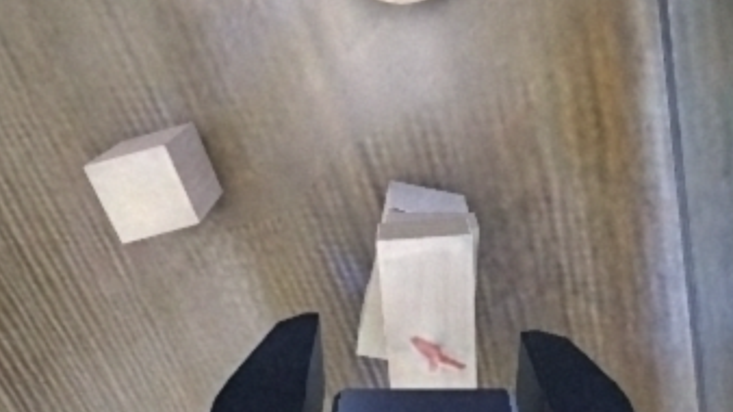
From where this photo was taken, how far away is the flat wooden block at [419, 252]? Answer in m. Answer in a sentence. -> It's about 0.181m away.
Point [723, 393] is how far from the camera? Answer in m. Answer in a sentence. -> It's roughly 0.254m from the lens.
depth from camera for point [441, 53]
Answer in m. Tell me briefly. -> 0.219m.
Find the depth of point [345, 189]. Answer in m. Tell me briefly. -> Maybe 0.239m.
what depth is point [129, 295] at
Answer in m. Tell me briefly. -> 0.261m from the camera.
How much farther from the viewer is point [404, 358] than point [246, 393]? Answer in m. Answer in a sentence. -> Point [404, 358] sits 0.068m further back.
